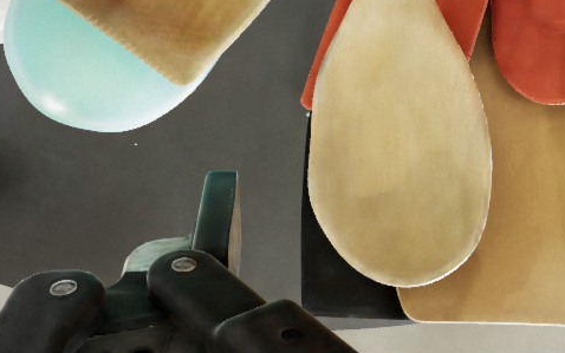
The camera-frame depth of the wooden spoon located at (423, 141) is 0.23 m.
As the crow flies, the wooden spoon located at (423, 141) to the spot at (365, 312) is 0.06 m.
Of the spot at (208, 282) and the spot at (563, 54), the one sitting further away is the spot at (563, 54).
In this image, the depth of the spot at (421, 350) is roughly 1.34 m.
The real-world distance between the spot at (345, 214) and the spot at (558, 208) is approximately 0.08 m.
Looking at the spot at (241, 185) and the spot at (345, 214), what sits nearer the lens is the spot at (345, 214).
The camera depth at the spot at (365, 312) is 0.23 m.
